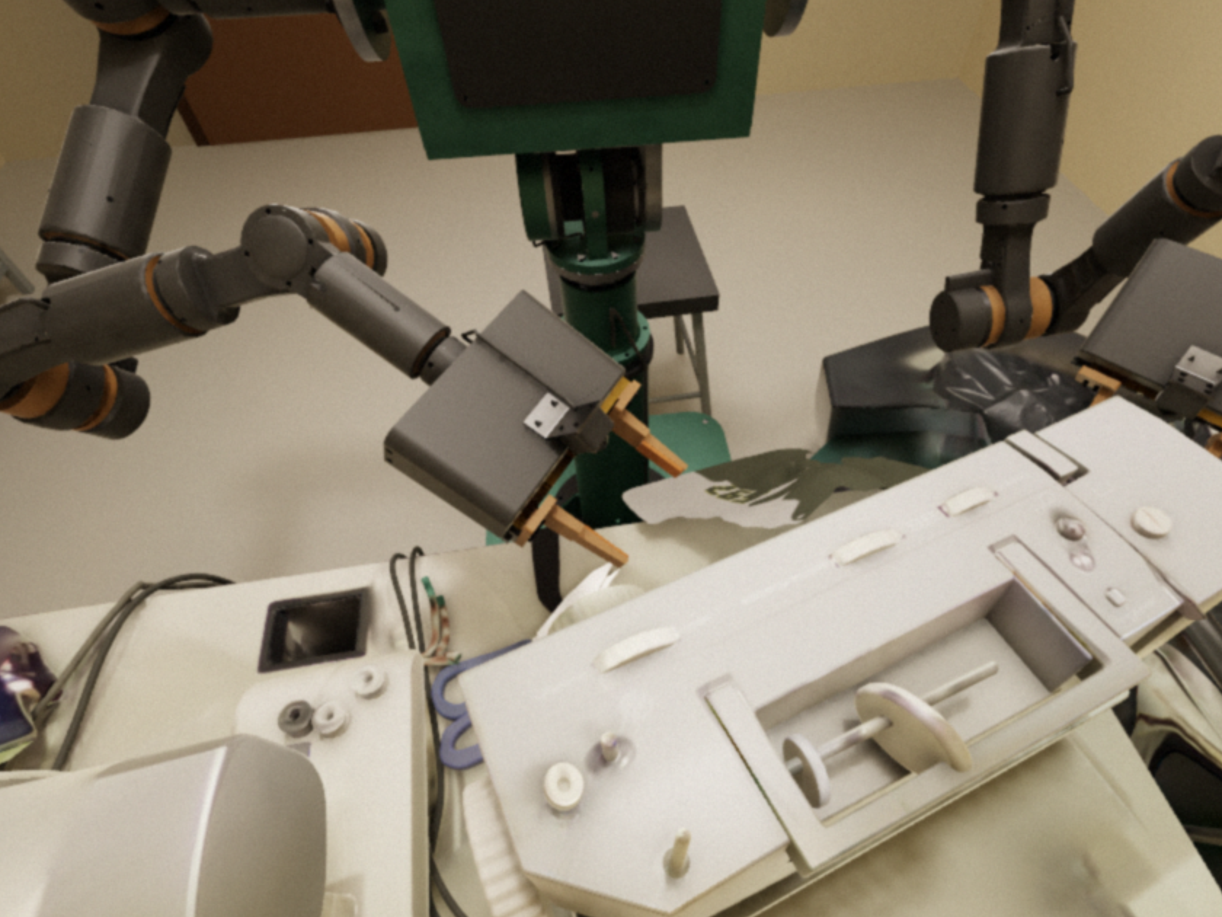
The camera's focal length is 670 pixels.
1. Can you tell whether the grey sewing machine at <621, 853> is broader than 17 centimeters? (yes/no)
no
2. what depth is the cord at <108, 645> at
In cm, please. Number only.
56.1
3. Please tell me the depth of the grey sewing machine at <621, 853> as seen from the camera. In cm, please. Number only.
22.5
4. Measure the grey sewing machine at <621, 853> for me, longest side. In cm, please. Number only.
38.1
